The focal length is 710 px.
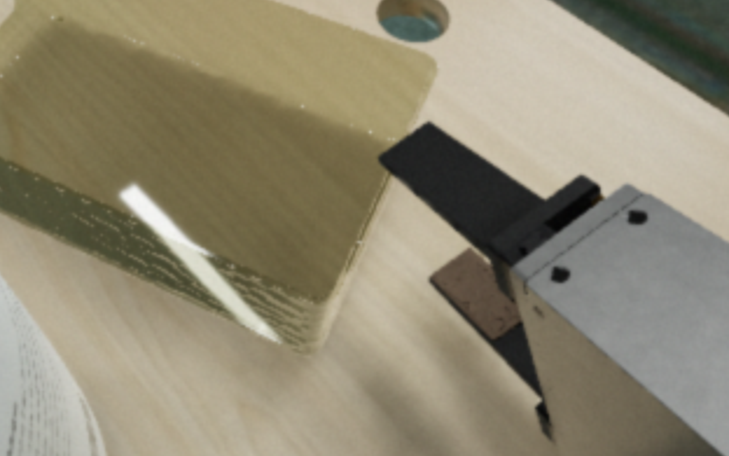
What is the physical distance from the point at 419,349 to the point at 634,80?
0.242 metres

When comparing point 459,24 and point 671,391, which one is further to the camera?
point 459,24

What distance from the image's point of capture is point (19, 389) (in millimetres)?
190

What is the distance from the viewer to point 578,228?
0.698ft

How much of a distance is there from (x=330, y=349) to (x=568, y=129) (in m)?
0.209

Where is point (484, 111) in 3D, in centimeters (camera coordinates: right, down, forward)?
(7.3, -7.4, 46.4)

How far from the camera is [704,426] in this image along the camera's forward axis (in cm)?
17.4

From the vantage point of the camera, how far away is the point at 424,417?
0.366 metres

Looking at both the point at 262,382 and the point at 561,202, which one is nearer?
the point at 561,202

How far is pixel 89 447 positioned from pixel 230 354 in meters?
0.098

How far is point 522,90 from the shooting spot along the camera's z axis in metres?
0.477

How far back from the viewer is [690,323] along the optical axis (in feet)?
0.618

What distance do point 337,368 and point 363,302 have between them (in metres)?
0.039

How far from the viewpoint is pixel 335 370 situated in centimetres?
36.9

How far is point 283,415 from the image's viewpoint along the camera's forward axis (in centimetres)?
35.5

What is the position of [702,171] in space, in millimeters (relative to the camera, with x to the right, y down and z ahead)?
(196, -35, 464)

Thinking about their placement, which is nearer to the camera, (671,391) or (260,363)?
(671,391)

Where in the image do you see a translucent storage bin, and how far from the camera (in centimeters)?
(283,202), 40.5 centimeters
